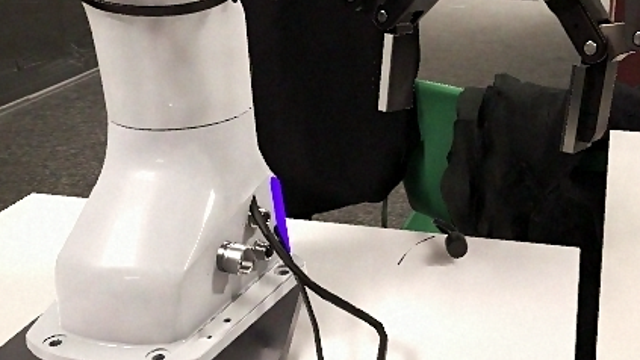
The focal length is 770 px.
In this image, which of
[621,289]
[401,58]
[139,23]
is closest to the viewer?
[401,58]

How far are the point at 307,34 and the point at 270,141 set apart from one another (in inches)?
6.75

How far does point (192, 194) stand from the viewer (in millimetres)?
576

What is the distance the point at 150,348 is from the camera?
0.553m

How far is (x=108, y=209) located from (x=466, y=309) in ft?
0.972

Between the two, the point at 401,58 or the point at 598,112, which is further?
the point at 401,58

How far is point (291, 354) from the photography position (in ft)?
1.987

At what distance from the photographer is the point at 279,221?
0.647m

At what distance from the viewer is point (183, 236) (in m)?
0.560

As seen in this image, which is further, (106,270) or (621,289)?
(621,289)

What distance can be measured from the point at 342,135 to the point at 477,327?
656 millimetres

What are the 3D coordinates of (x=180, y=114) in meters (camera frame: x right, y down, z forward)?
(-0.099, -0.048, 0.572)

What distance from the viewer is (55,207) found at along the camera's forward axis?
88.4 centimetres

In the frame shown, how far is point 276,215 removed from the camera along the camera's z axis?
2.112 feet

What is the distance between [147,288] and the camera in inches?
21.44

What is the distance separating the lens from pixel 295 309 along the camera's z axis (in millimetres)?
640

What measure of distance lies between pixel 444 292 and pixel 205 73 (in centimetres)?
28.0

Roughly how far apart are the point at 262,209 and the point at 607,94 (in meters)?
0.347

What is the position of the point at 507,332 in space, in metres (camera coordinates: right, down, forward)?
(0.151, 0.122, 0.612)

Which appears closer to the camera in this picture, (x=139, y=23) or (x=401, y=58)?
(x=401, y=58)

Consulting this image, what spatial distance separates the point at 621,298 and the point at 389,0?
17.78 inches

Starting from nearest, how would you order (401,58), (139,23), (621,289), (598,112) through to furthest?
1. (598,112)
2. (401,58)
3. (139,23)
4. (621,289)

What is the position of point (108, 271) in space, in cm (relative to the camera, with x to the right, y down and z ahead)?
(-14.3, 6.2, 55.1)
